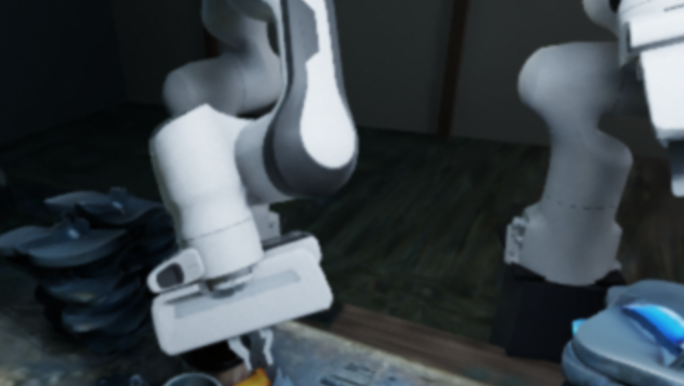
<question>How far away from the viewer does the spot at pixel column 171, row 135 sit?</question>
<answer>513 mm</answer>
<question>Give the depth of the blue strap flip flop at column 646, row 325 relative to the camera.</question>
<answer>582 mm</answer>
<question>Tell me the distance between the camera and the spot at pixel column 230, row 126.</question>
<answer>572 mm</answer>
